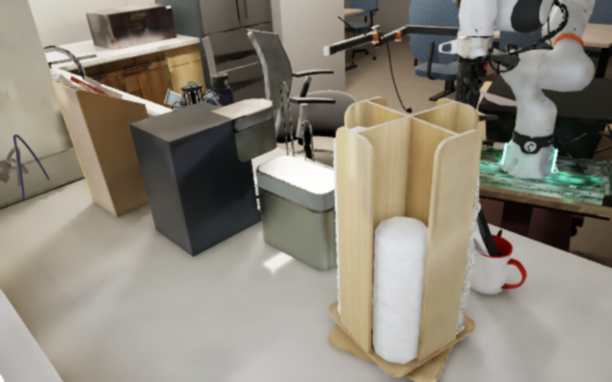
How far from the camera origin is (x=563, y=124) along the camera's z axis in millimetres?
1595

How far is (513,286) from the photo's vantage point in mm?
1020

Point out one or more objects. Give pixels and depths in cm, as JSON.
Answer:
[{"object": "white mug", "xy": [492, 282], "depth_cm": 102.3}, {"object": "dark rectangular box", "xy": [202, 152], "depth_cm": 115.0}]

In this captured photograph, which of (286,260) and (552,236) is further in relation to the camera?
(552,236)

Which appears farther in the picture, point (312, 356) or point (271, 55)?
point (271, 55)

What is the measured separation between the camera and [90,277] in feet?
3.882

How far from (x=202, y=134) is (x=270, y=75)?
5.764 ft

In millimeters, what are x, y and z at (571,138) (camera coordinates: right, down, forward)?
(914, -179, 1612)

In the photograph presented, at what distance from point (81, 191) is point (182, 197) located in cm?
65.6

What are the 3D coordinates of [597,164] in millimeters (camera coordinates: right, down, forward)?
(965, -87, 1551)

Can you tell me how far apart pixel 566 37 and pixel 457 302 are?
92.5 cm

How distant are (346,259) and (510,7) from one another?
0.770 metres

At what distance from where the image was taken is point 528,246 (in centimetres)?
119.2

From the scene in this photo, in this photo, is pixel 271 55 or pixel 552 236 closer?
pixel 552 236

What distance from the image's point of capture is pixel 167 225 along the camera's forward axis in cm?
127.8

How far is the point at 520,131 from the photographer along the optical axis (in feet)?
4.788

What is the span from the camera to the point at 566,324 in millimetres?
957

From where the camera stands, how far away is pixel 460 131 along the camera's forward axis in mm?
810
